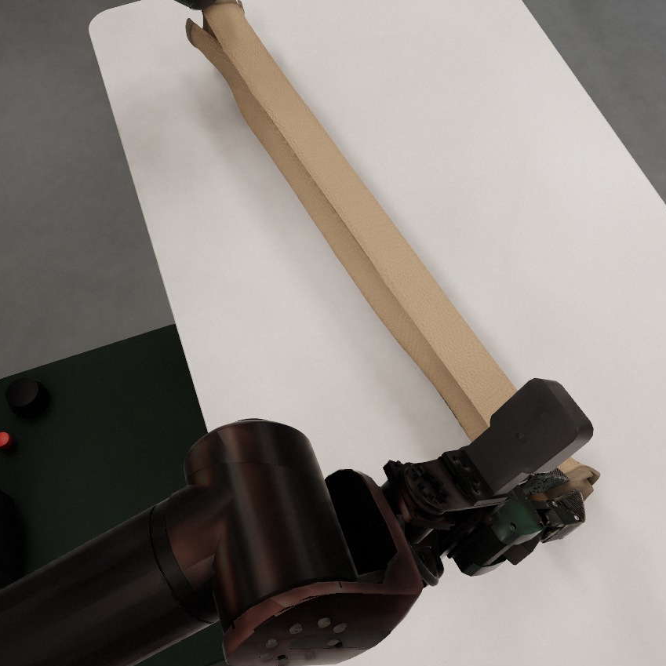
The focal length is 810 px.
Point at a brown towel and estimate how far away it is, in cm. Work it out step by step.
Position in the image: (382, 243)
Opposite edges: (322, 235), (374, 198)
Apparent size = √((374 - 322)² + (235 - 198)²) = 64 px
Physical size ≈ 7.5 cm
Distance = focal length × physical size / apparent size = 810 × 7.5 / 64 = 94.9 cm
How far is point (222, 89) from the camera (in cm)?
109.9
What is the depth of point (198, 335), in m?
0.91
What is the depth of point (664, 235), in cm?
95.9
